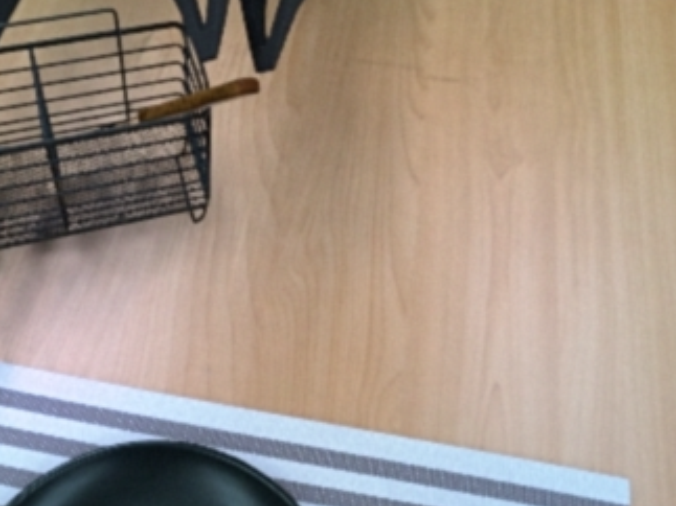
1. what depth is the black wire utensil basket at [49, 147] at
Answer in inches.
18.9
2. what depth is the spot at [530, 155] at
Answer in inches.
26.6
3. what depth is the spot at [559, 124] at
Answer in inches.
27.5
4. what depth is the spot at [605, 452] at
Answer in inches.
21.6
5. what depth is the spot at [415, 13] at
Answer in inches.
29.7
6. what depth is the spot at [551, 358] at
Answer in inches.
22.9
7. I want to know how far the spot at [264, 1] is from the camera. Answer in inches.
19.5
